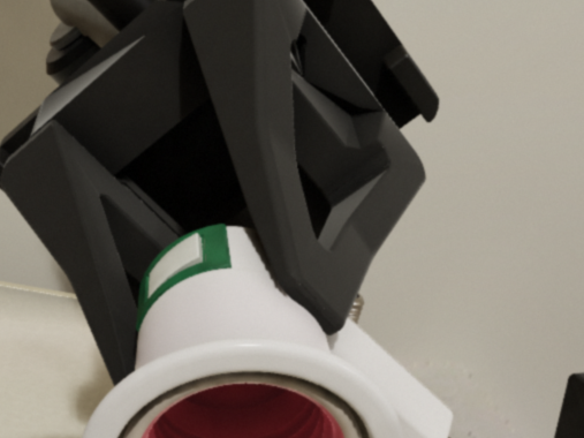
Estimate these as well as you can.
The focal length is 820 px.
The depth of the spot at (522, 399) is 101.7 cm.
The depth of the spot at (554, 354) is 100.9 cm.
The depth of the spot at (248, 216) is 20.9 cm.
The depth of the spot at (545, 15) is 90.2 cm.
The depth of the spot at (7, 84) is 81.7 cm.
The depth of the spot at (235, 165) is 14.8 cm.
